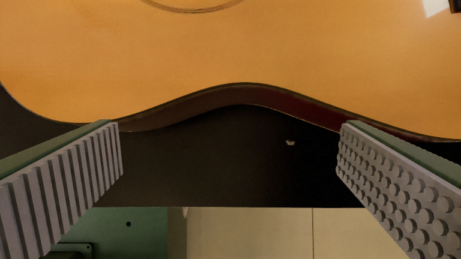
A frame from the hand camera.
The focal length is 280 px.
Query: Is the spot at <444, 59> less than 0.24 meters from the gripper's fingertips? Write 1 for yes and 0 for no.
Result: 1
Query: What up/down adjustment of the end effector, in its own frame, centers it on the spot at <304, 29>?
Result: Up 52 millimeters
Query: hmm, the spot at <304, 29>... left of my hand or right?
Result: Right
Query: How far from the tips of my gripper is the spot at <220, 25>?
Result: Roughly 88 millimeters
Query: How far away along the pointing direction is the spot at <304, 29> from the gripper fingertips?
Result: Roughly 68 millimeters
